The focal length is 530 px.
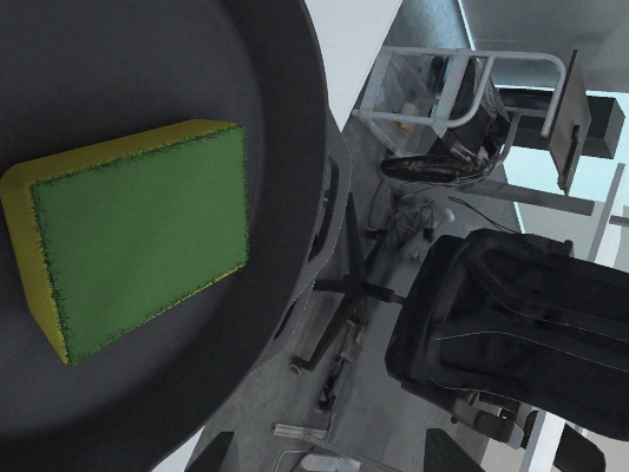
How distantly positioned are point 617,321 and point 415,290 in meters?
0.56

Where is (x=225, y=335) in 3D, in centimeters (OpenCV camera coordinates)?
(-4.5, 5.1, 27.3)

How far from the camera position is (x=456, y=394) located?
1.52m

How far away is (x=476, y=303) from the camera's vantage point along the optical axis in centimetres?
146.7

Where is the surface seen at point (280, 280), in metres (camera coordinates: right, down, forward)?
(-0.018, 0.023, 0.281)

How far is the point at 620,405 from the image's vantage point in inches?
48.55

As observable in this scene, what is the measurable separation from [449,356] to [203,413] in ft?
4.34

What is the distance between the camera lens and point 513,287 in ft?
4.76

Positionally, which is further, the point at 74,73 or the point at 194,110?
the point at 194,110

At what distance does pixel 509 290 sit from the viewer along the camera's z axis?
4.749 ft

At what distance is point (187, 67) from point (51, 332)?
4.55 inches

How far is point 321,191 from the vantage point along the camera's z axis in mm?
275

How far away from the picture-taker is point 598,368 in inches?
50.05

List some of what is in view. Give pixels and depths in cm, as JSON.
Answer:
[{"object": "white trolley", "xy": [397, 94], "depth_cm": 197.6}, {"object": "yellow green sponge", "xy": [154, 253], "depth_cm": 19.9}]

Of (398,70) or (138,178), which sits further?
(398,70)

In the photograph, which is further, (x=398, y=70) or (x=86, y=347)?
(x=398, y=70)

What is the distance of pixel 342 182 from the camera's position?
28.9 centimetres

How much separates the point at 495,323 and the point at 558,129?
1.908 feet
